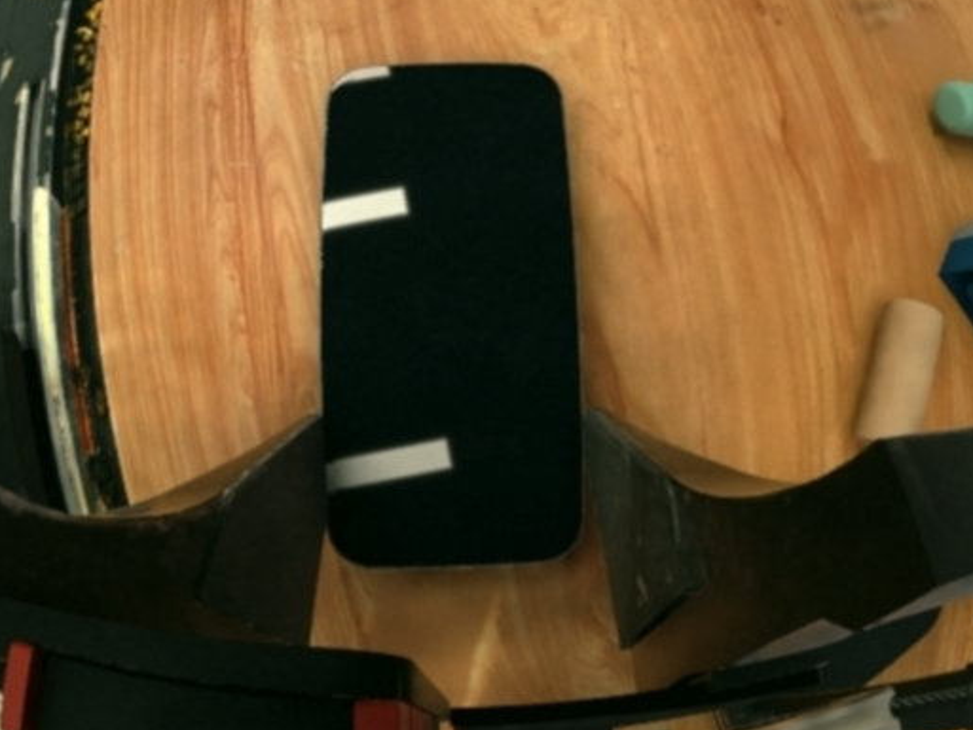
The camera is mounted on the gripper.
* **the phone located at <469, 363> width (real) (mm):** 70
* **true distance the phone located at <469, 363> to the small wooden cylinder located at <899, 327> (mm):** 144
* **camera range to the phone located at <469, 363> (mm):** 141
